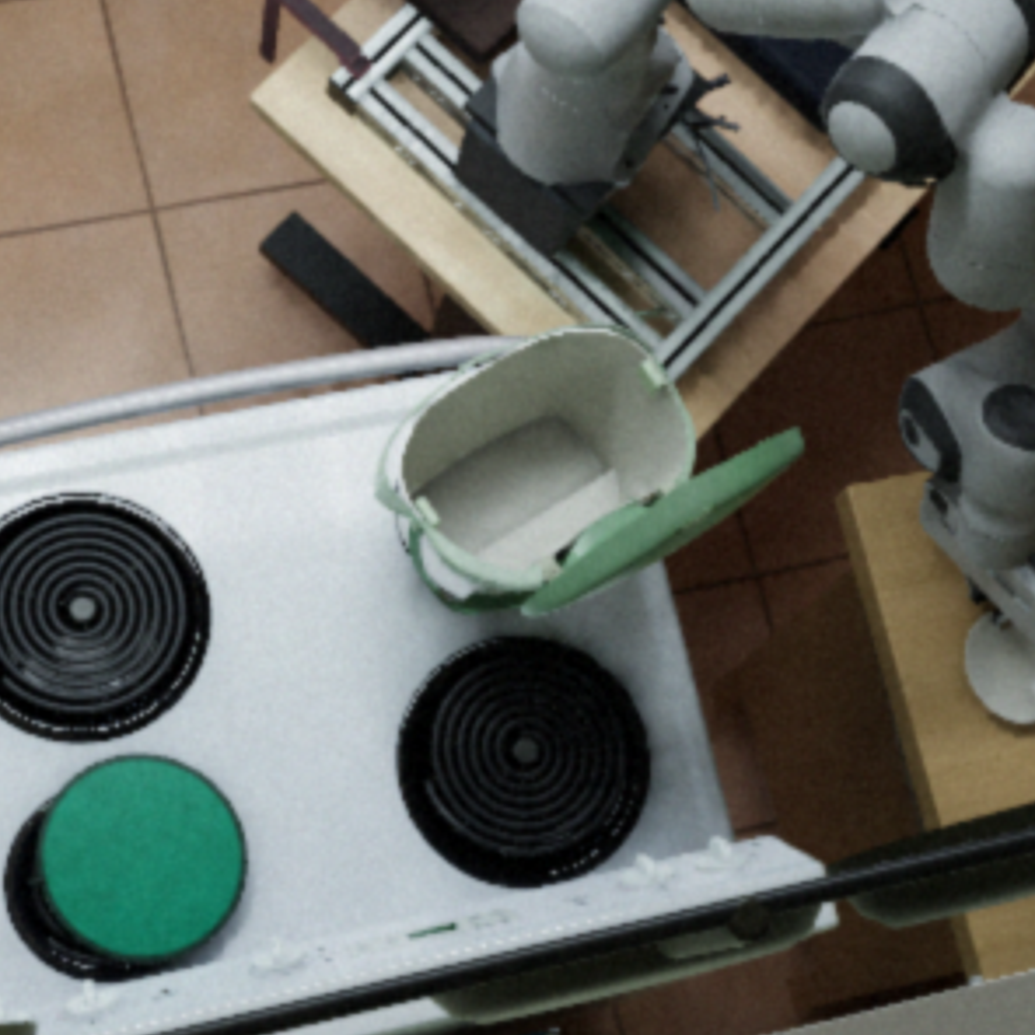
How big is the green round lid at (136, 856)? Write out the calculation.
Physical size ≈ 19.4 cm
Opposite edges: (38, 832), (244, 883)
Size in the image = √((244 - 38)² + (883 - 832)²) = 212 px
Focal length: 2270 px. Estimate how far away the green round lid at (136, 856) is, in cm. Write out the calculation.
Depth = focal length × physical size / size in the image = 2270 × 19.4 / 212 = 207.7 cm
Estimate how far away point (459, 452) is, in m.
2.228
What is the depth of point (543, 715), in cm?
221.2
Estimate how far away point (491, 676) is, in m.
2.210
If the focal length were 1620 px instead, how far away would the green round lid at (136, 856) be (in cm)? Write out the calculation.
Depth = focal length × physical size / size in the image = 1620 × 19.4 / 212 = 148.2 cm
